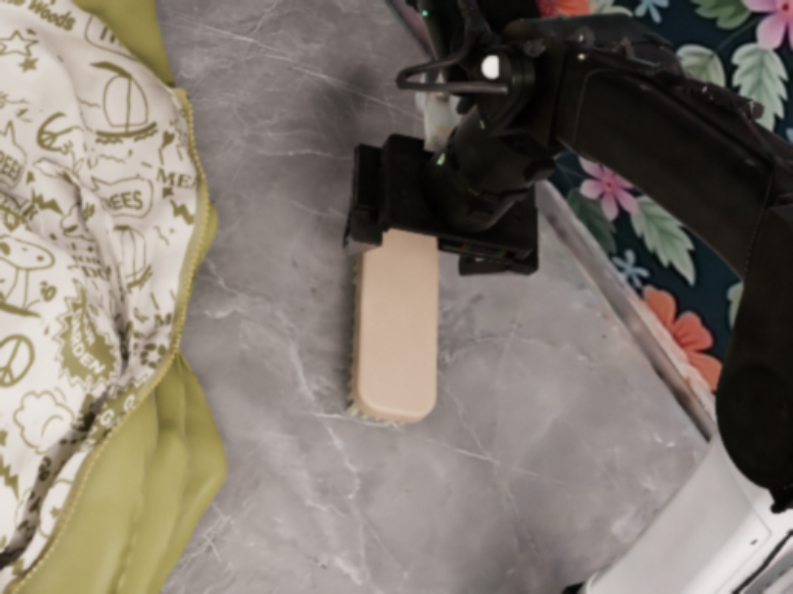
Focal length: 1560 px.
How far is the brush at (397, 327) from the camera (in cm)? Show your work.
Real size ≈ 5.7 cm
Edge pixels: (354, 326), (436, 328)
Size in the image = √((436 - 354)² + (328 - 326)²) = 82 px
Depth = focal length · real size / size in the image = 1560 · 5.7 / 82 = 108.4 cm
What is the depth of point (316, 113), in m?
1.136
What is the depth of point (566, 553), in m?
1.072
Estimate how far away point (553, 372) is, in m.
1.126
